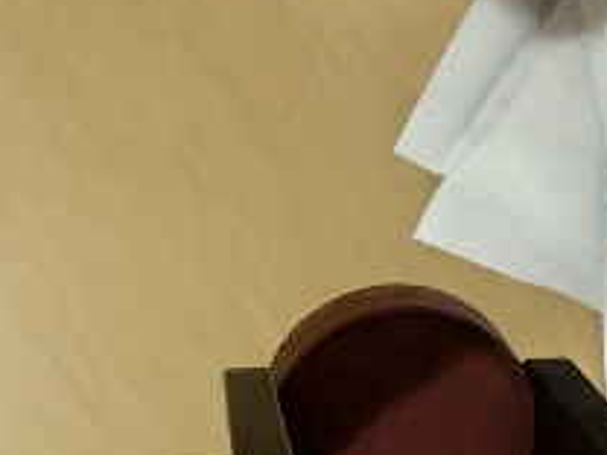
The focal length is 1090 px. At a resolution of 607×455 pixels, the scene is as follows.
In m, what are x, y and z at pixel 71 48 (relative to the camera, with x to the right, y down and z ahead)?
(-0.059, -0.046, 0.277)

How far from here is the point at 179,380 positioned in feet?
1.003

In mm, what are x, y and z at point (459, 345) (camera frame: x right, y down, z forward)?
(22, 17, 161)

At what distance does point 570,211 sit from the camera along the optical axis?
0.302 m

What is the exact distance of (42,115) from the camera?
11.05 inches

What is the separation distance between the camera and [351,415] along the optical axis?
0.163 metres

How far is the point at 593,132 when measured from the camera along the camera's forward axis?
29.2cm

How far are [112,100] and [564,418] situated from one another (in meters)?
0.165

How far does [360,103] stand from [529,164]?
0.047 metres

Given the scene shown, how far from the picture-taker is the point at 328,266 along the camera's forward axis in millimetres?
302

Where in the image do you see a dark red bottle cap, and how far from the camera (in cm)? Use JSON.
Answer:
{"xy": [439, 380], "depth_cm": 16.3}

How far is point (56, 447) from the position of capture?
30.7cm

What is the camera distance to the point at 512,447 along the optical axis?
16.7 centimetres
